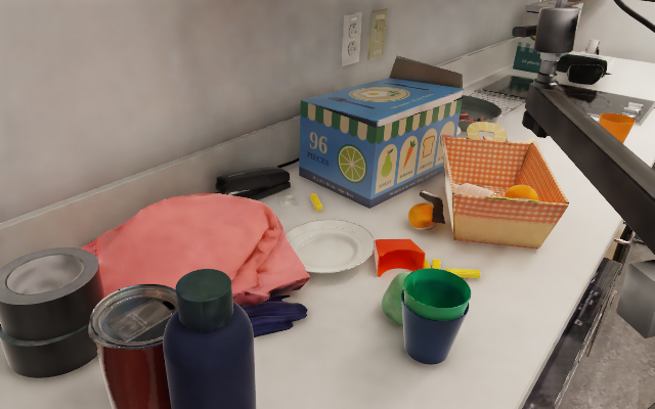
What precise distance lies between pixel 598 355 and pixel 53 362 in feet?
6.189

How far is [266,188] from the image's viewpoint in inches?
39.89

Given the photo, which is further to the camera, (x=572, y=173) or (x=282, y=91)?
(x=572, y=173)

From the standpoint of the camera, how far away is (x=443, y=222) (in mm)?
898

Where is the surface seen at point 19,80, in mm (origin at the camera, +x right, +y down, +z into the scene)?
(-391, -158, 662)

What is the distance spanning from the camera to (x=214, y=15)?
34.38 inches

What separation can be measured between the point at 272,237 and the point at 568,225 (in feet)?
1.796

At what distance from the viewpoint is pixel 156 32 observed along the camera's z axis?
0.795m

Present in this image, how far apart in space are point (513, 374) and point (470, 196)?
0.294 m

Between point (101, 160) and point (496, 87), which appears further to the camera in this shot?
point (496, 87)

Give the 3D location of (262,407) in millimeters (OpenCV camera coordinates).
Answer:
(-71, 222, 570)

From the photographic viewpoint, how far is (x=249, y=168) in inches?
41.02

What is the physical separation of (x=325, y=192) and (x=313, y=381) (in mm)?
490

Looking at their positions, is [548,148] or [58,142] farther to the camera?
[548,148]

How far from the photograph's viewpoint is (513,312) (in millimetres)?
729

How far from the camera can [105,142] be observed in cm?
78.6

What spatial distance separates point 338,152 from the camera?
0.998 m
